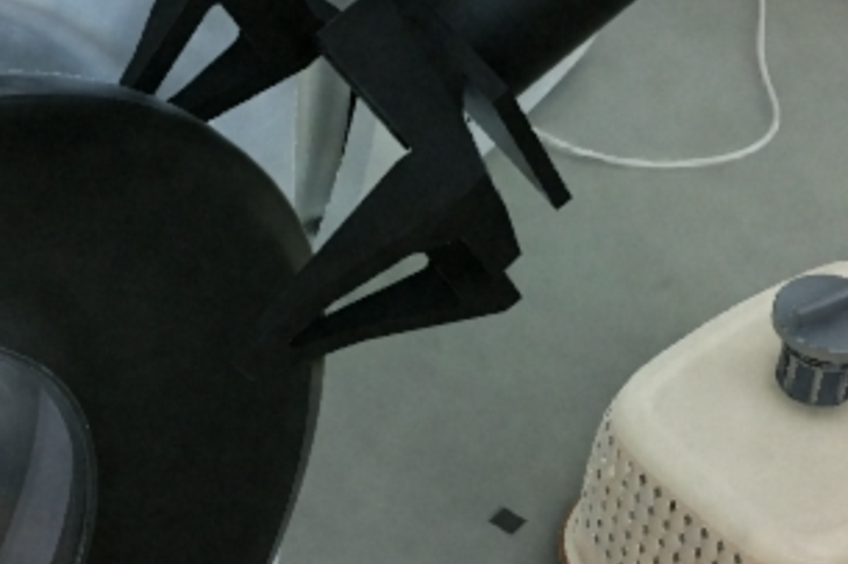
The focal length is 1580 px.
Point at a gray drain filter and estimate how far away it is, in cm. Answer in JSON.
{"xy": [807, 332], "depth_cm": 91.2}
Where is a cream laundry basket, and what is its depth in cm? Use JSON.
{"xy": [735, 426], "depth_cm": 94.1}
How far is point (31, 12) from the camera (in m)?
0.46
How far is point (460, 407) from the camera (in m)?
1.15
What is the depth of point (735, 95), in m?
1.38
